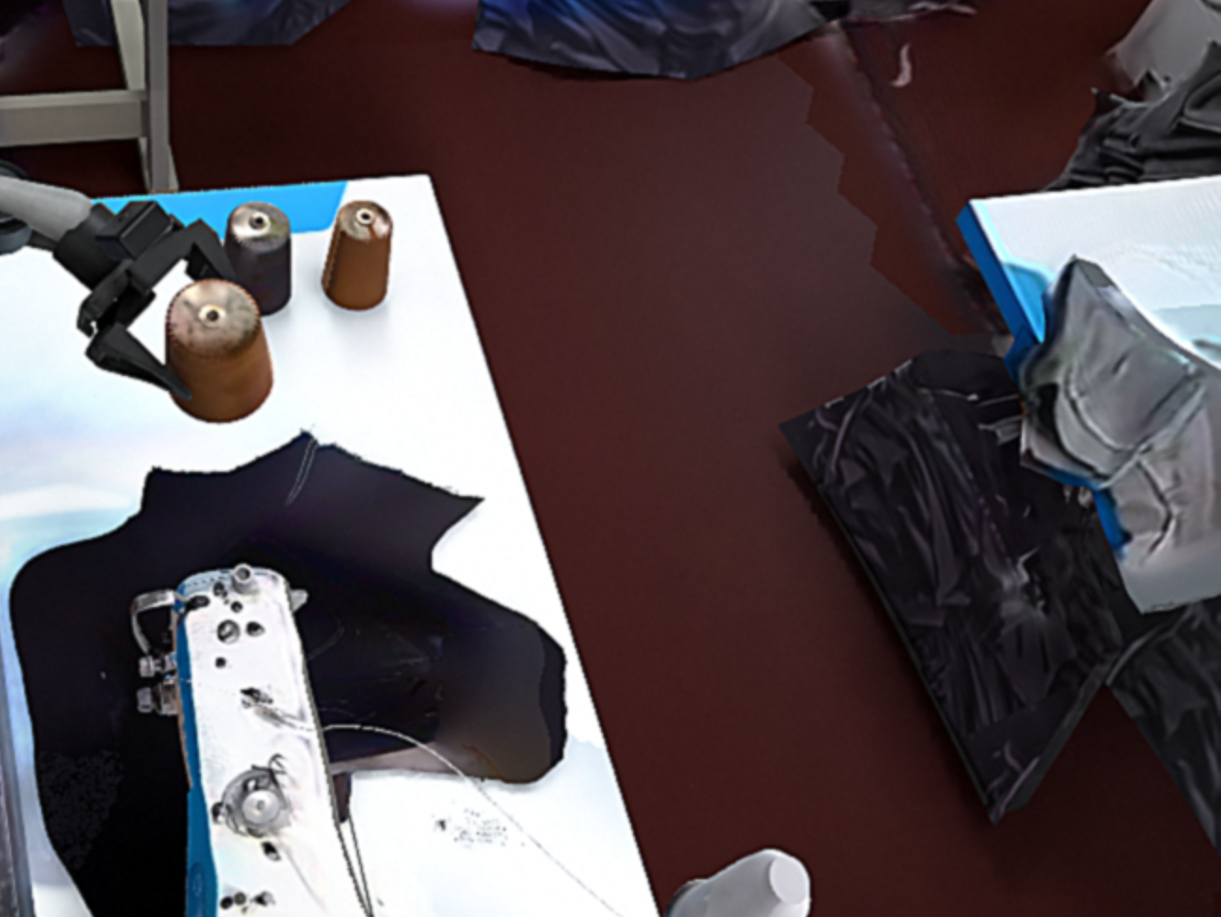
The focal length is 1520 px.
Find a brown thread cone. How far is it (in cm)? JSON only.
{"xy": [222, 388], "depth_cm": 114.5}
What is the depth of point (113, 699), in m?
1.30
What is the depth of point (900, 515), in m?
2.36
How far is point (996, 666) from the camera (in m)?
2.21
